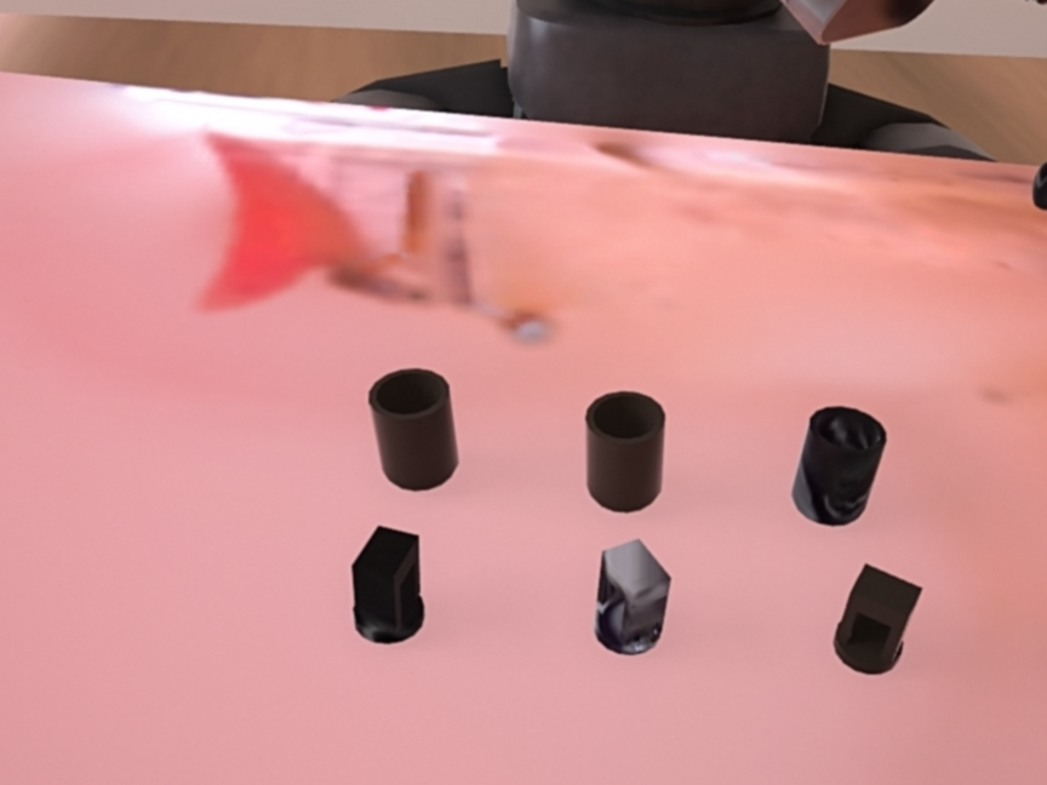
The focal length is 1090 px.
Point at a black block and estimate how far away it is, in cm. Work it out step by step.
Location: (394, 566)
Opposite edges: (386, 527), (389, 644)
Size in the image = √((389 - 386)² + (644 - 527)²) = 117 px
True size ≈ 1.9 cm
Distance = focal length × true size / size in the image = 1090 × 1.9 / 117 = 17.7 cm
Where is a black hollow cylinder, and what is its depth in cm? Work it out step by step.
Location: (423, 434)
Opposite edges: (405, 369), (421, 490)
Size in the image = √((421 - 405)² + (490 - 369)²) = 122 px
True size ≈ 2.3 cm
Distance = focal length × true size / size in the image = 1090 × 2.3 / 122 = 20.5 cm
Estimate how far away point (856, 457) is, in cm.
19.8
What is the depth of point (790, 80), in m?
0.433
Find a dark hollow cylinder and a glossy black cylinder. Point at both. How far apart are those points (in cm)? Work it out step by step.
Dark hollow cylinder: pixel (634, 465), depth ≈ 19.8 cm
Glossy black cylinder: pixel (858, 447), depth ≈ 21.1 cm
Gap in the image plane ≈ 4.4 cm
Depth gap = 21.1 - 19.8 = 1.3 cm
Straight-line distance = √(gap in the image plane² + depth gap²) = √(4.4² + 1.3²) = 4.6 cm
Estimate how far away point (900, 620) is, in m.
0.174
